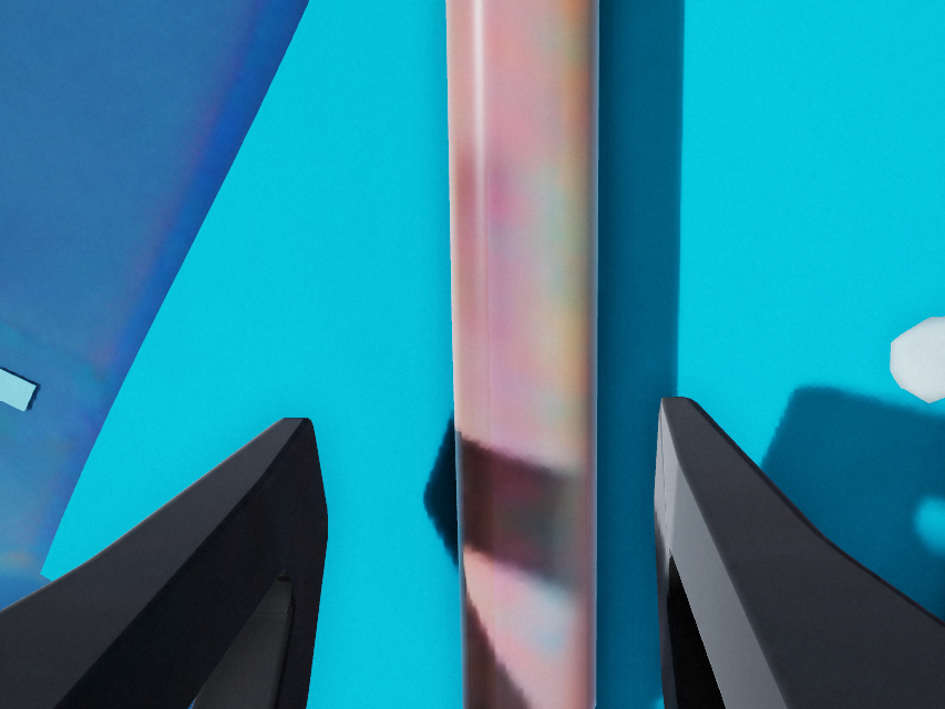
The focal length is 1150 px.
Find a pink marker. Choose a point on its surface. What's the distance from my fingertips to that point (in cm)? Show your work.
Where the fingertips would meet: pixel (487, 462), depth ≈ 11.0 cm
Pink marker: pixel (523, 528), depth ≈ 11.4 cm
Ahead = object depth - fingertip depth = 11.4 - 11.0 = 0.4 cm
Right of the fingertips ≈ 0.3 cm
Down from the fingertips ≈ 0.7 cm
Total distance = √(ahead² + right² + down²) = √(0.4² + 0.3² + 0.7²) = 0.9 cm
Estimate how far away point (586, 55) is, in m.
0.10
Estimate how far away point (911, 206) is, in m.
0.12
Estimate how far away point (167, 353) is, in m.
0.12
